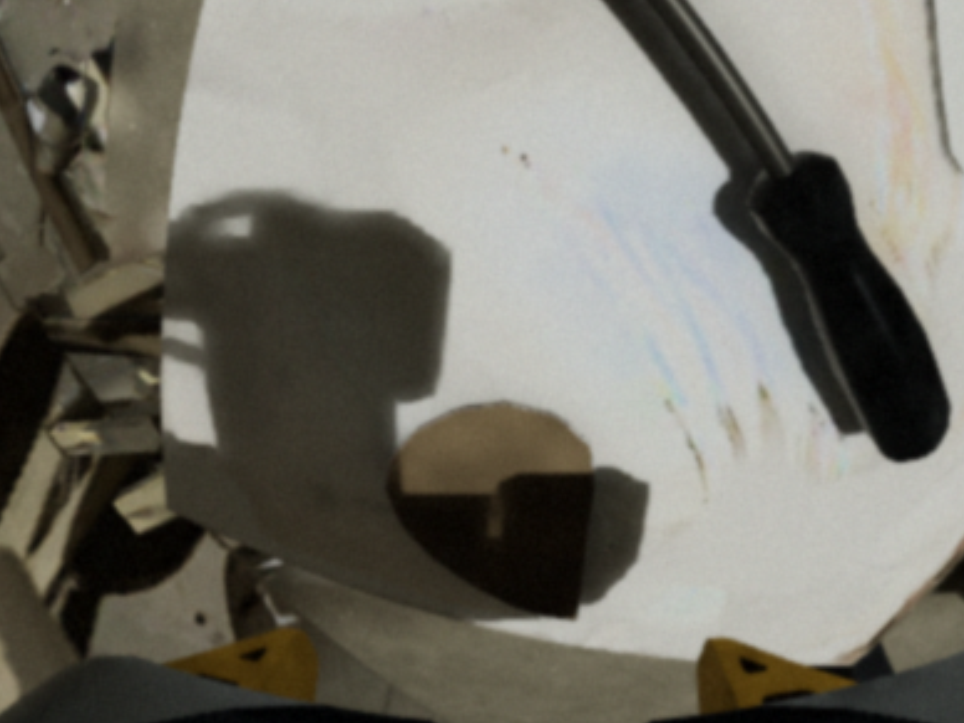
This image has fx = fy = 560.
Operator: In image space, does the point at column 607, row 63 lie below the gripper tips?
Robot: No.
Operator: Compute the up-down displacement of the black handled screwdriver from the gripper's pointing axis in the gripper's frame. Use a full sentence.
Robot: To bring the jaws onto the black handled screwdriver vertically in the wrist view, the gripper should travel 7.6 centimeters up.
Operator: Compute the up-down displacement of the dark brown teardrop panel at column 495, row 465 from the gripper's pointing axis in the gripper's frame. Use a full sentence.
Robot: To bring the jaws onto the dark brown teardrop panel at column 495, row 465 vertically in the wrist view, the gripper should travel 0.8 centimeters up.
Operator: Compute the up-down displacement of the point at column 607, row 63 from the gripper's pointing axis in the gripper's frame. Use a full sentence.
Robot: To bring the jaws onto the point at column 607, row 63 vertically in the wrist view, the gripper should travel 10.6 centimeters up.
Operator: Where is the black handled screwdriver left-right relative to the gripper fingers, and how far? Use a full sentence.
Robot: To be in line with the black handled screwdriver, the fingertips should slide 6.1 centimeters right.
